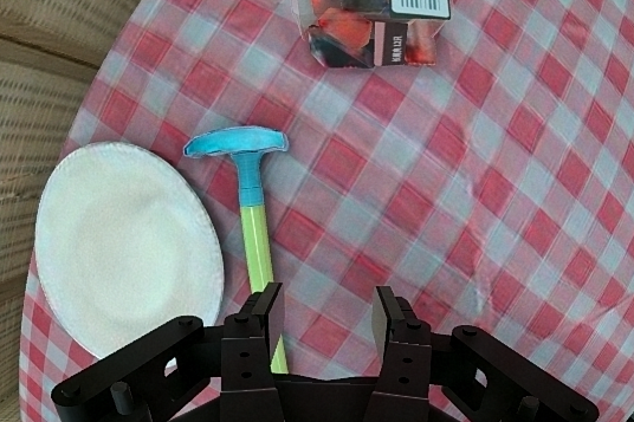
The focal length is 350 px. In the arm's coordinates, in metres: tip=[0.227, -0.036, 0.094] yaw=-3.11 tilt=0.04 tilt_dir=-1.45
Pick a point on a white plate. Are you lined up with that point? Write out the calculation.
White plate: at (96, 255)
Where the gripper would land: (331, 251)
Error right in the picture ≈ -0.213 m
Error up in the picture ≈ -0.016 m
Picture right, in the arm's axes = (cos(yaw), sin(yaw)) = (cos(-3.11), sin(-3.11)) = (-1.000, -0.032)
Picture up, in the arm's axes = (-sin(yaw), cos(yaw)) = (0.032, -1.000)
Move = error right × picture right + error up × picture up = -0.213 × (-1.000, -0.032) + (-0.016) × (0.032, -1.000) = (0.212, 0.023) m
New position = tip + move = (0.227, -0.036) + (0.212, 0.023) = (0.439, -0.013) m
Distance to move = √(0.212² + 0.023²) = 0.213 m
Lined up (within 0.02 m)? 0.213 ≥ 0.02, so no
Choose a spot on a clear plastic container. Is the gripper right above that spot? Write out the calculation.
Clear plastic container: at (380, 41)
Where the gripper would land: (331, 251)
Error right in the picture ≈ 0.029 m
Error up in the picture ≈ 0.153 m
Picture right, in the arm's axes = (cos(yaw), sin(yaw)) = (cos(-3.11), sin(-3.11)) = (-1.000, -0.032)
Picture up, in the arm's axes = (-sin(yaw), cos(yaw)) = (0.032, -1.000)
Move = error right × picture right + error up × picture up = 0.029 × (-1.000, -0.032) + 0.153 × (0.032, -1.000) = (-0.024, -0.154) m
New position = tip + move = (0.227, -0.036) + (-0.024, -0.154) = (0.203, -0.190) m
Distance to move = √((-0.024)² + (-0.154)²) = 0.156 m
Lined up (within 0.02 m)? 0.156 ≥ 0.02, so no
